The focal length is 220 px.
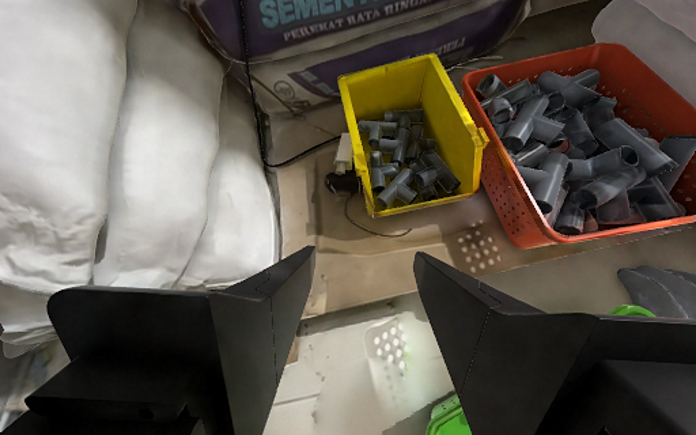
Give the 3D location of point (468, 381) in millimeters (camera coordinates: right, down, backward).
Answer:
(37, 51, -67)

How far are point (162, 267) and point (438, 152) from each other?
0.406 m

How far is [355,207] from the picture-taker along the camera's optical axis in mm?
336

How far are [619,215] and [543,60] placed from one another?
22.5 centimetres

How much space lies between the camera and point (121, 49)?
22.8cm

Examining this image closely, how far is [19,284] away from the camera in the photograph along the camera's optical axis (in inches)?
6.54

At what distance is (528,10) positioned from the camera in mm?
372

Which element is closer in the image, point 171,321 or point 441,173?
point 171,321

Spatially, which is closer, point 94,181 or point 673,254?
point 94,181

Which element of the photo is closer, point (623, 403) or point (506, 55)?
point (623, 403)

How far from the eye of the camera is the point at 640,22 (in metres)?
0.290

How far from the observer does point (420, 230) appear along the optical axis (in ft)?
1.013

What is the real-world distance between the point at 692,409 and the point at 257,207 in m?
0.390

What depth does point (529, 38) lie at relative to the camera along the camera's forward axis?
43.0 centimetres

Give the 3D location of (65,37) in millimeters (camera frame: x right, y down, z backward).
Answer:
(-232, -148, -179)

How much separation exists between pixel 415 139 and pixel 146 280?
0.395 metres

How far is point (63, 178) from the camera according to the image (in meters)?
0.158
